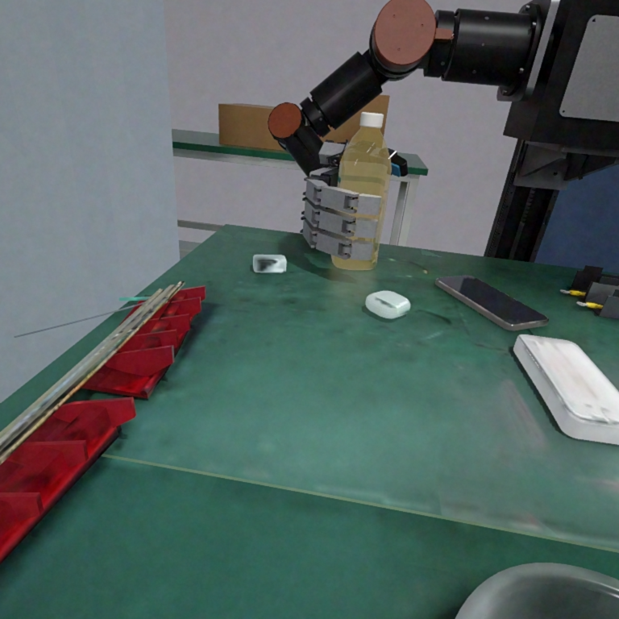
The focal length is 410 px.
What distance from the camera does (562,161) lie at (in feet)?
3.59

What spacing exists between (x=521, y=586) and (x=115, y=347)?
0.33 meters

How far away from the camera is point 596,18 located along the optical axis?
77.3cm

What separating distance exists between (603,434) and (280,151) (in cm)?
187.3

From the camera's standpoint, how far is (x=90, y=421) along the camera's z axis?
0.29 m

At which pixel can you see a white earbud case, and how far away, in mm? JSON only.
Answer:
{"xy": [376, 305], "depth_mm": 523}

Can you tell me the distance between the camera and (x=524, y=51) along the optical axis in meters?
0.83

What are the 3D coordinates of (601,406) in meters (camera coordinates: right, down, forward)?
(0.263, 0.087, 0.370)

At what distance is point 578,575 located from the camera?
206 mm

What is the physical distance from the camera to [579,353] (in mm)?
452

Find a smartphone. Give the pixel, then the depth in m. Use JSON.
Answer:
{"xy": [488, 306], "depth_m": 0.568}

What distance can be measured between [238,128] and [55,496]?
6.614ft

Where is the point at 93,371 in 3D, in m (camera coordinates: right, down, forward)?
(-0.174, 0.050, 0.331)

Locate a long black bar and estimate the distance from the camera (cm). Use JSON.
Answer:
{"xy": [580, 289], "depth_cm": 67.6}

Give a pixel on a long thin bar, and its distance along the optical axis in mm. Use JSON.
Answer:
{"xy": [35, 424], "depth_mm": 276}

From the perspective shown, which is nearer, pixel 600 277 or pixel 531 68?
pixel 600 277

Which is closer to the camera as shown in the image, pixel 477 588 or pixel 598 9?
pixel 477 588

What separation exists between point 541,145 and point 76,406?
1.09m

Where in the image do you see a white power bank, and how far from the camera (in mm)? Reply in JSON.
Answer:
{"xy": [583, 396], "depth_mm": 380}

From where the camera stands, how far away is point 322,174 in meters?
0.66

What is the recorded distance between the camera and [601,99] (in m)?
0.83

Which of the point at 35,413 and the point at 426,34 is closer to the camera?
the point at 35,413
